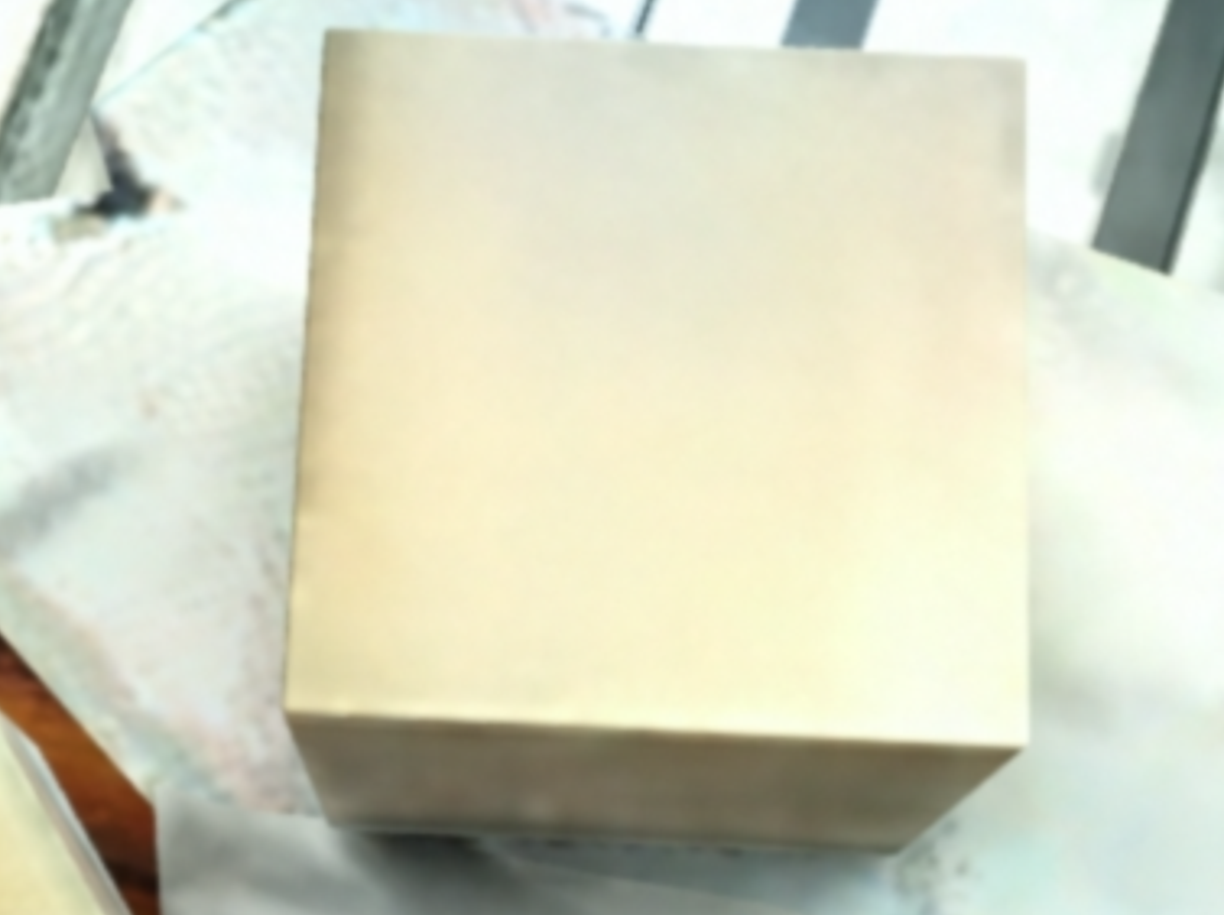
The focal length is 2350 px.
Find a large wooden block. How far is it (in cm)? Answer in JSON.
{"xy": [592, 472], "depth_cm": 19.0}
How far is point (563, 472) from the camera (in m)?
0.190
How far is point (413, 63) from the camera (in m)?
0.198
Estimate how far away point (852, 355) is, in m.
0.192
